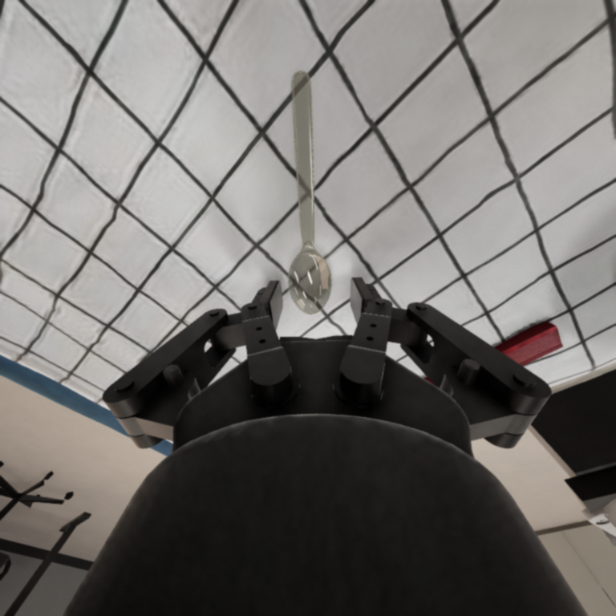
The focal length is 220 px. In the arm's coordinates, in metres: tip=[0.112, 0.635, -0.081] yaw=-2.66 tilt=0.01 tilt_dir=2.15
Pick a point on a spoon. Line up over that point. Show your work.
Spoon: pixel (303, 286)
Spot straight below the gripper: (315, 288)
Gap right in the picture ≈ -0.009 m
Gap up in the picture ≈ 0.002 m
Picture right, in the arm's axes = (cos(yaw), sin(yaw)) = (cos(-2.66), sin(-2.66)) = (-0.886, -0.463)
Picture up, in the arm's axes = (-sin(yaw), cos(yaw)) = (0.463, -0.886)
Move = gap right × picture right + gap up × picture up = -0.009 × (-0.886, -0.463) + 0.002 × (0.463, -0.886) = (0.009, 0.002) m
Goal = tip + move = (0.112, 0.635) + (0.009, 0.002) = (0.121, 0.637) m
Distance to move = √(0.009² + 0.002²) = 0.009 m
Already lined up (within 0.02 m)? 0.009 < 0.02, so yes
